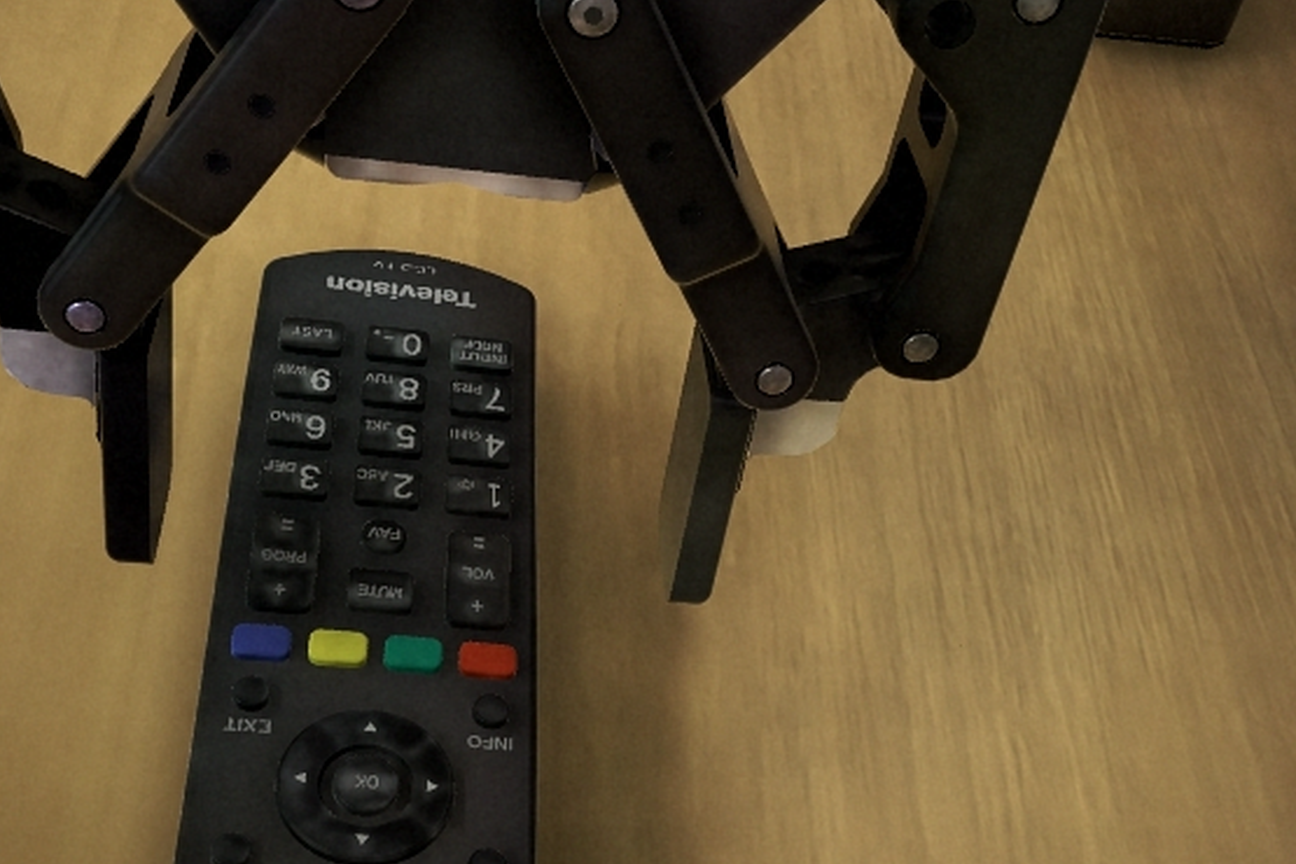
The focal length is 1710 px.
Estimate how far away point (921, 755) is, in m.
0.291
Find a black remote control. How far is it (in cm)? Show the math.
Pixel: (342, 718)
Edges: (205, 649), (536, 649)
Size in pixels = 536 - 205 = 331 px
Real size ≈ 4.9 cm
Depth = focal length · real size / size in pixels = 1710 · 4.9 / 331 = 25.3 cm
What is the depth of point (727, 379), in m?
0.221
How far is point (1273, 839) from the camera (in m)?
0.292
